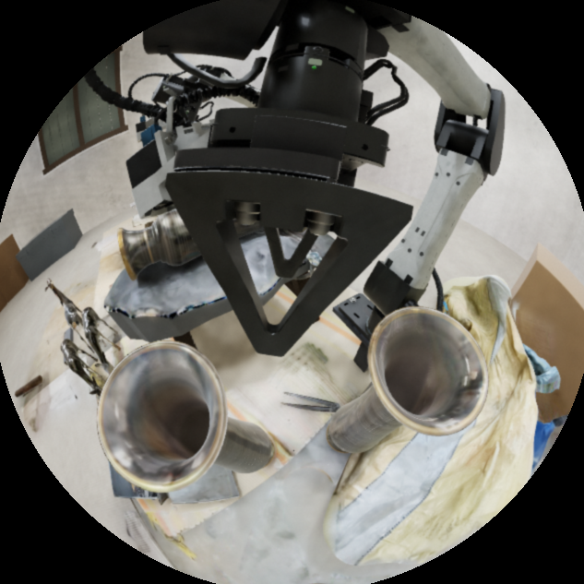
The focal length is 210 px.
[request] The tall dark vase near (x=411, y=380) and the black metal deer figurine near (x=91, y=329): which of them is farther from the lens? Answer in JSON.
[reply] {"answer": "black metal deer figurine"}
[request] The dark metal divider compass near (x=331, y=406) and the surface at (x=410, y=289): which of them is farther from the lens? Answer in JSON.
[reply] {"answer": "dark metal divider compass near (x=331, y=406)"}
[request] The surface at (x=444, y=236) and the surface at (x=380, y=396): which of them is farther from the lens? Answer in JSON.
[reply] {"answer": "surface at (x=444, y=236)"}
